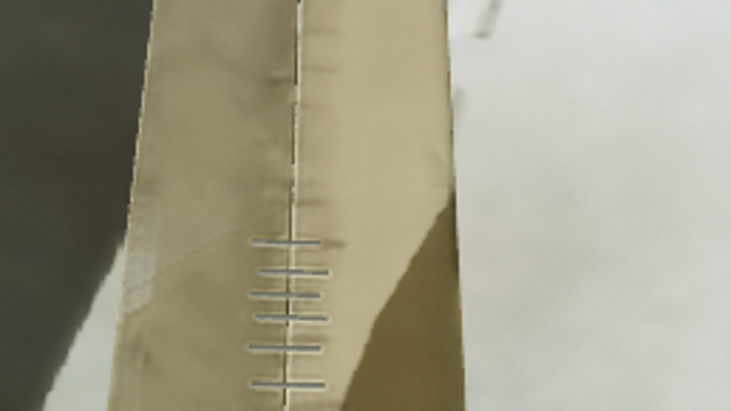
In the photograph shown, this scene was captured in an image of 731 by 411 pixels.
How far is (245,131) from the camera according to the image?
274mm

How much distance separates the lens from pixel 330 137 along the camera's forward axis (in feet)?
0.90

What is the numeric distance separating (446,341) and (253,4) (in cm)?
7.6

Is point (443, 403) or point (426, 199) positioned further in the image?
point (426, 199)

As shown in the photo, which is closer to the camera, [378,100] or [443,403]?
[443,403]

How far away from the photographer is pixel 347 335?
247mm

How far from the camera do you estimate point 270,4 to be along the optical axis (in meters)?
0.29

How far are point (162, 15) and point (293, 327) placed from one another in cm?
6.9

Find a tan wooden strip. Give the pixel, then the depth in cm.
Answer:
[270, 307], 25.0 cm

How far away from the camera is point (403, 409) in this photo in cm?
23.9

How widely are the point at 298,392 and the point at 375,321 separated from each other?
0.054 feet

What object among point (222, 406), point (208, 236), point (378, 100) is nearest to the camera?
point (222, 406)

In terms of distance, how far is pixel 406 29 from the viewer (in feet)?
0.96

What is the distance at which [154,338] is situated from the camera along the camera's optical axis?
0.804ft

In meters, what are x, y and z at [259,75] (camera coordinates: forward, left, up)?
(0.283, 0.017, 0.020)

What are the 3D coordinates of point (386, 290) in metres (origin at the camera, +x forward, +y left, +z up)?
(0.253, -0.003, -0.012)

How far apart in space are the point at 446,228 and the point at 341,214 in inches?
0.61

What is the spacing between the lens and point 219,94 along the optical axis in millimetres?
280
